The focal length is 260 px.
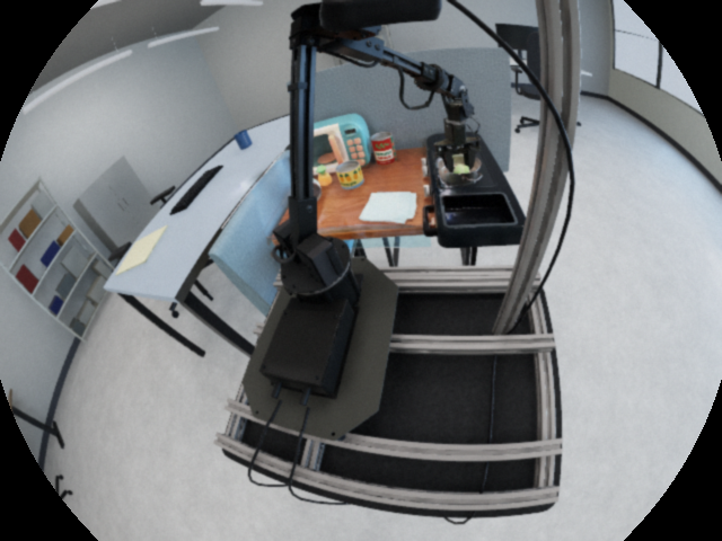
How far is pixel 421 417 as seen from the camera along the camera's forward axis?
11.62 inches

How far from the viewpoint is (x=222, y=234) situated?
55.5 cm

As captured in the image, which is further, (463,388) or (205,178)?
(205,178)

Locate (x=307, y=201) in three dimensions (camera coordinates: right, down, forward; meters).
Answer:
(-0.059, -0.077, 0.277)

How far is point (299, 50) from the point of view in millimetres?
189

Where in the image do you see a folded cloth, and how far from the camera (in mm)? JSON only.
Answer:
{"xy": [399, 206], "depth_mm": 565}

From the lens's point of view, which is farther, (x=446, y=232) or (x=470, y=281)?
(x=446, y=232)

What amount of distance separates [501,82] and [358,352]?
2.624 ft

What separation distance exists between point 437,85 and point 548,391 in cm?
46.5

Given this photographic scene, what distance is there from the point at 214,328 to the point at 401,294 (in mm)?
609

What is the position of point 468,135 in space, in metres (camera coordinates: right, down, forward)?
(0.322, -0.403, 0.658)

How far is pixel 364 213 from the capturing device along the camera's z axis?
0.58 meters

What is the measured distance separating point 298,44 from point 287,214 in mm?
518

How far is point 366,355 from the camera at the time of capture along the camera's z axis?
0.31 metres

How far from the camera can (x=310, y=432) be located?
25.4 centimetres

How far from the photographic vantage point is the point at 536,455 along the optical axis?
0.19m

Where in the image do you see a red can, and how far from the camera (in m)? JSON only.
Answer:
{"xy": [379, 148], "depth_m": 0.684}

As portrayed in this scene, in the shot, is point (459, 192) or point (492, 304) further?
point (459, 192)

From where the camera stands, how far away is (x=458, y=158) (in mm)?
528

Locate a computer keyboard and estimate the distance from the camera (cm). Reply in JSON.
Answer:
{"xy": [200, 185], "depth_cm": 100.8}
